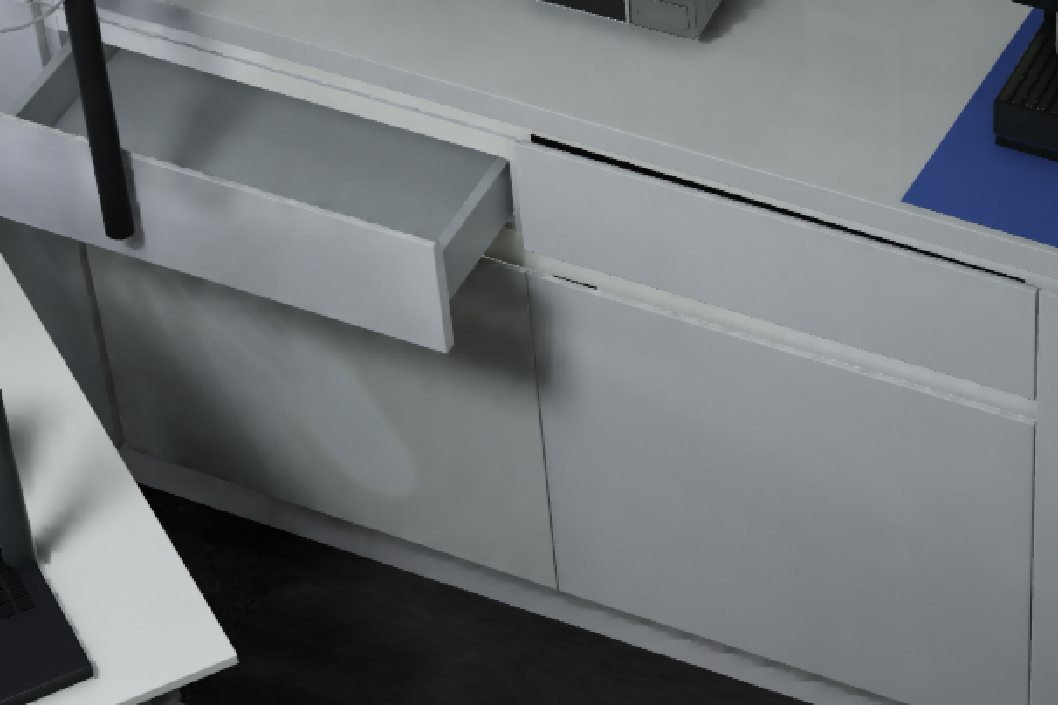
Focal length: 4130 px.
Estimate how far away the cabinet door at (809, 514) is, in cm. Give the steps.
Real span ≈ 59.6 cm
Opposite edges: (543, 436), (1033, 581)
Span in the image = √((1033 - 543)² + (581 - 436)²) = 511 px
Depth = focal length × real span / span in the image = 4130 × 59.6 / 511 = 481.7 cm
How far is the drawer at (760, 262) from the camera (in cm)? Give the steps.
Real span ≈ 59.4 cm
Opposite edges: (518, 191), (1036, 344)
Span in the image = √((1036 - 518)² + (344 - 191)²) = 540 px
Depth = focal length × real span / span in the image = 4130 × 59.4 / 540 = 454.3 cm
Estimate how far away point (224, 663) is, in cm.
399.9
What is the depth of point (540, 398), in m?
4.67
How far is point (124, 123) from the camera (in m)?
4.63
